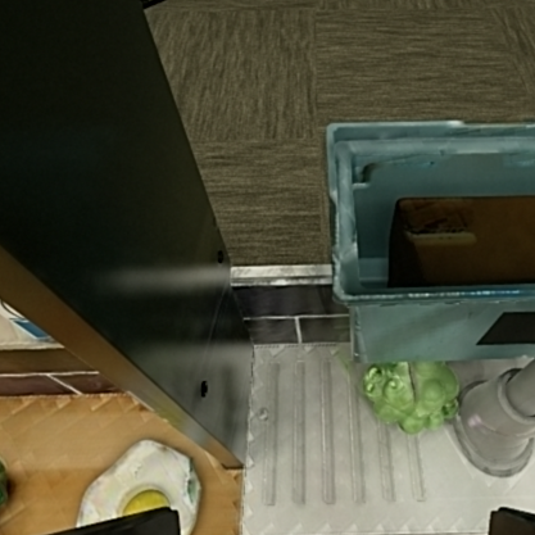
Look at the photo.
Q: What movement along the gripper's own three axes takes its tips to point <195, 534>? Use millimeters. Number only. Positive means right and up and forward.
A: -80, -185, 157
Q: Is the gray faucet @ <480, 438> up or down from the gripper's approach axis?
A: down
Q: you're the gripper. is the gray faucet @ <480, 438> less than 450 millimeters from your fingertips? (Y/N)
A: Y
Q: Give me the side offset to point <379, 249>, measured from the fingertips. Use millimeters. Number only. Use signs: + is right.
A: 32
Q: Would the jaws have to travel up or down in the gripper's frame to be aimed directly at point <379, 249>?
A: down
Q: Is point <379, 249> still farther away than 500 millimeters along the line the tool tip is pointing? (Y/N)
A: N
